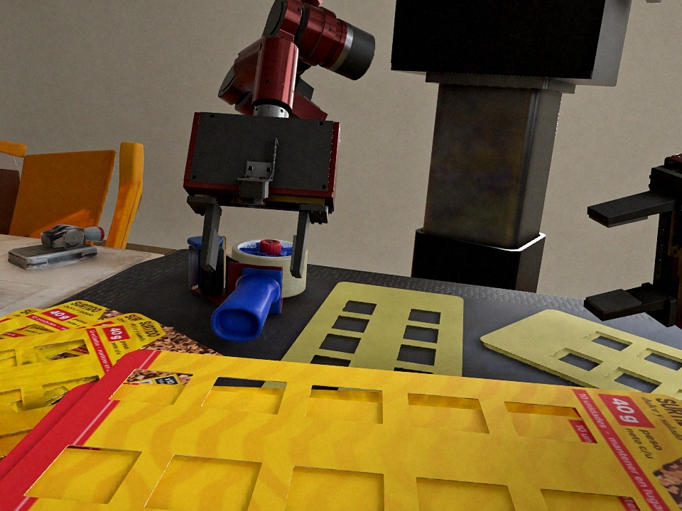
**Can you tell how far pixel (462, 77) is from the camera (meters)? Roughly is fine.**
~0.80 m

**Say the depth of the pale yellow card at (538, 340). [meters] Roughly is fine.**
~0.62 m

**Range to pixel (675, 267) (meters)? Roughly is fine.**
~0.51 m

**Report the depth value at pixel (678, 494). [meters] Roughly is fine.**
~0.26 m

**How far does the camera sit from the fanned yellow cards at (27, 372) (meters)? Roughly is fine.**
~0.46 m

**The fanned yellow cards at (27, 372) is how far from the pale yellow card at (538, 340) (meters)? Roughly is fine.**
~0.48 m

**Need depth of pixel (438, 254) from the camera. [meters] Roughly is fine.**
~0.88 m

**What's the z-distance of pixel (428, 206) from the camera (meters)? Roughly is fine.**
~0.88 m

